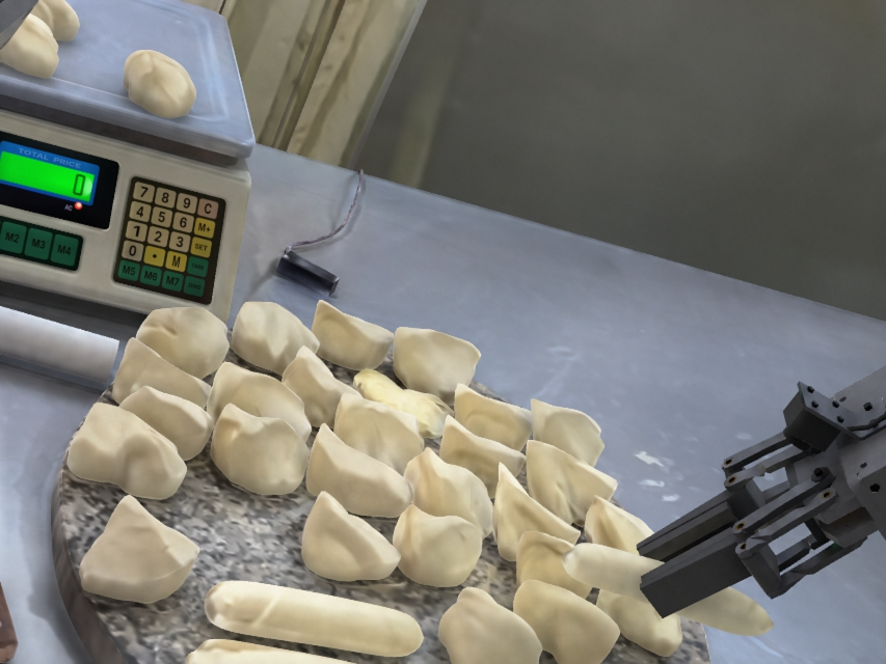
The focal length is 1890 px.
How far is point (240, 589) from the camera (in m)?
0.942
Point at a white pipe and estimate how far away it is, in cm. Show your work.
Location: (55, 340)
Edge pixels: (47, 367), (60, 323)
Apparent size = sqrt((60 - 47)^2 + (367 - 323)^2) = 46 px
Physical size ≈ 2.7 cm
Depth = focal length * physical size / apparent size = 1890 * 2.7 / 46 = 110.9 cm
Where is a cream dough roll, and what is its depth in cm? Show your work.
Location: (273, 602)
Edge pixels: (204, 601), (422, 635)
Apparent size = sqrt((422 - 204)^2 + (635 - 601)^2) = 221 px
Physical size ≈ 11.5 cm
Depth = focal length * physical size / apparent size = 1890 * 11.5 / 221 = 98.3 cm
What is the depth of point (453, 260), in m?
1.492
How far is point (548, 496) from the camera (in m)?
1.163
